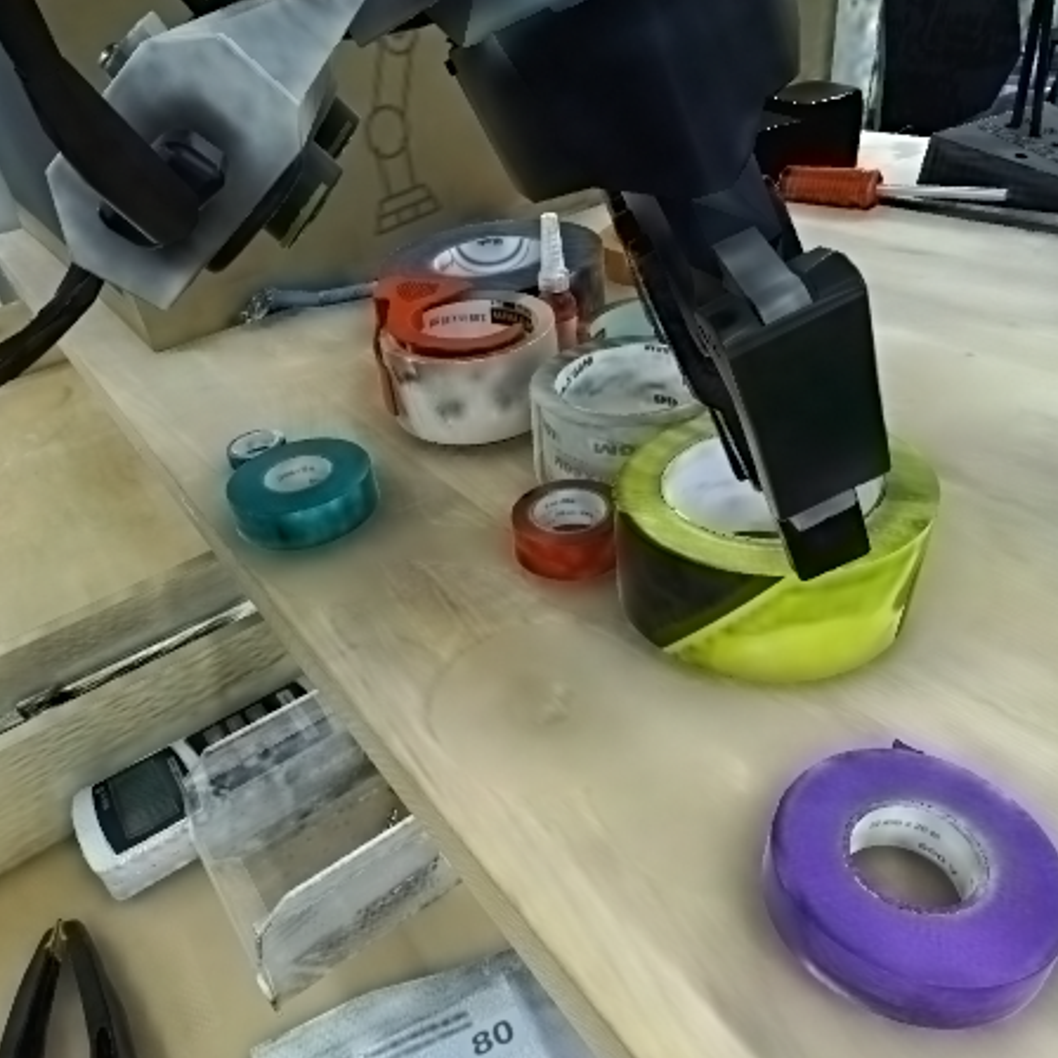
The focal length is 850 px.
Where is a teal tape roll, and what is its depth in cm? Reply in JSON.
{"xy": [308, 482], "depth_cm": 44.5}
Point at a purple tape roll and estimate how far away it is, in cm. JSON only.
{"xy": [858, 797], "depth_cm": 23.9}
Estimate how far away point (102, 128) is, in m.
0.10
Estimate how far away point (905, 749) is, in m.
0.25
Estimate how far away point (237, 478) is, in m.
0.43
